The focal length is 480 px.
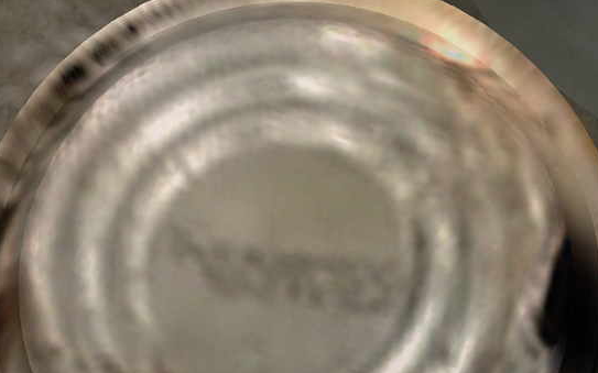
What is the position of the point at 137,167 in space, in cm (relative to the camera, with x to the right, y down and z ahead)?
(-1.9, -0.2, 5.7)

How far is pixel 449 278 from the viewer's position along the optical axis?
0.197ft

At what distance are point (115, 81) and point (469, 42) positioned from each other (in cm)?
4.1

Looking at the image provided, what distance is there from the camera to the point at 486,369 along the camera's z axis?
0.202ft

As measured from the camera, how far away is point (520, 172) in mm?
58

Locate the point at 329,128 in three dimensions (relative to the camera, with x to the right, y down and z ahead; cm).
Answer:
(0.4, -0.7, 5.7)

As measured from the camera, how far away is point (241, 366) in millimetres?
62

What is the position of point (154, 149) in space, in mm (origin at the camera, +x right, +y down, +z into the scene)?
(-17, -4, 57)

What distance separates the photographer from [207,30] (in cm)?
5.5

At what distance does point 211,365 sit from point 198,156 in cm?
2.7

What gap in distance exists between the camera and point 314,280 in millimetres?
60

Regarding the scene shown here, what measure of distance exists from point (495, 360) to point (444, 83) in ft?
0.115

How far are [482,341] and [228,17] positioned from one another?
0.050 metres

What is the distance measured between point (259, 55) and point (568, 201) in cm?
4.0

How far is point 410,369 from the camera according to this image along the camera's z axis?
6.2 cm

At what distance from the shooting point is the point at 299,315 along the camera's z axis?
0.061 metres

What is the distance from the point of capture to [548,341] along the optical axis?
6.1 centimetres
